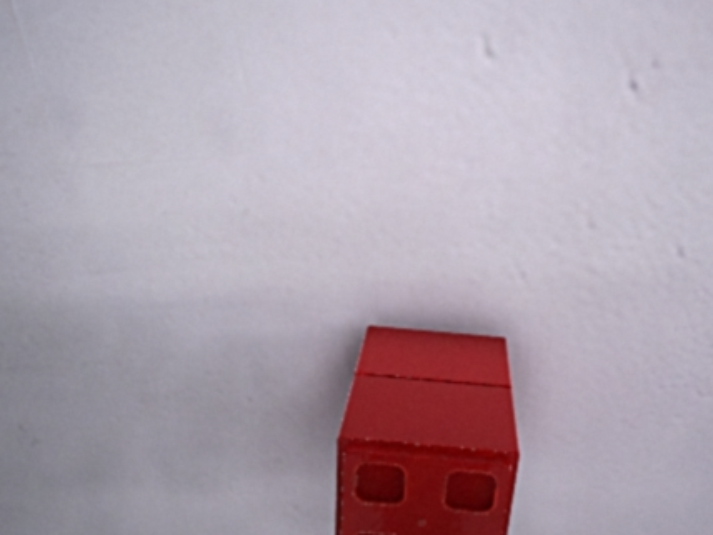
1. In terms of depth, which comes first from the camera: the spot at (257, 472) or the spot at (372, 534)? Tell me briefly.
Closer: the spot at (372, 534)
2. What depth would a depth sensor at the camera report for the spot at (540, 17)? Tell me briefly.
It's 119 mm away.
3. Estimate the camera's range to the red toy building brick at pixel (437, 519). Tell me briefly.
117 mm or so.
4. Distance, the red toy building brick at pixel (437, 519) to the spot at (523, 54)? Tell me briefly.
About 85 mm, straight-line.
5. Looking at this photo, what's the depth of the spot at (274, 509)? Tell me briefly.
Looks like 176 mm.
6. How far does the spot at (567, 412) sit from the spot at (372, 534)? Tell me briefly.
Straight line: 57 mm.
7. From the camera, how far is the spot at (473, 462)? Tell me briefly.
111 mm.
8. What's the depth of the spot at (567, 412) in this frame? Tell me briefly.
Maybe 152 mm.
